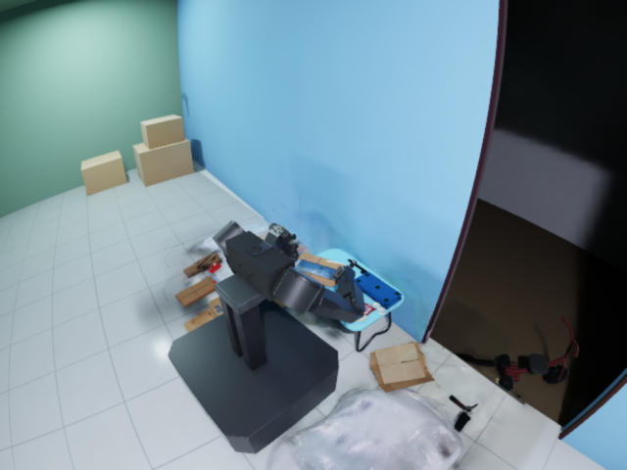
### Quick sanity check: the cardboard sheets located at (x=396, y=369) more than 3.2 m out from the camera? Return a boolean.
False

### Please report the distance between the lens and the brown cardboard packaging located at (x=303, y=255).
Around 1.85 m

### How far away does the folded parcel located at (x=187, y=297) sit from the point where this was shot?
Around 1.84 m

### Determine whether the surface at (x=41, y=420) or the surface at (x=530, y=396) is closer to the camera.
The surface at (x=41, y=420)

